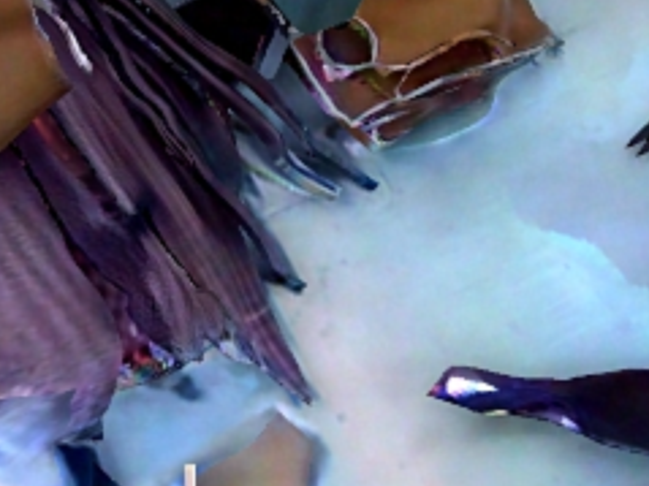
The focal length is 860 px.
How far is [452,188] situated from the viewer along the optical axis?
585mm

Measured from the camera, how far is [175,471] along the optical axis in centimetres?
48.5

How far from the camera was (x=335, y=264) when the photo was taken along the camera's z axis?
21.68 inches

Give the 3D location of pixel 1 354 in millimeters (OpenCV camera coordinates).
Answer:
(-165, 57, 429)

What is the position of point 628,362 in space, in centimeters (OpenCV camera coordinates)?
(19.2, 7.7, 55.4)

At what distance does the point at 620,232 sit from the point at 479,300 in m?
0.11

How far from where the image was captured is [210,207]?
0.51 meters

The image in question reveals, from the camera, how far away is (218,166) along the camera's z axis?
1.788 ft

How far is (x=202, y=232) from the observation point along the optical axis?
0.50 meters

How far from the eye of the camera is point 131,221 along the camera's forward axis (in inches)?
17.90

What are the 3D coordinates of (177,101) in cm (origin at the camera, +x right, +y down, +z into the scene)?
(-9.0, -8.5, 52.6)

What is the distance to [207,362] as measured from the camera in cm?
51.3

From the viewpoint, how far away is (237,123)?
0.58m
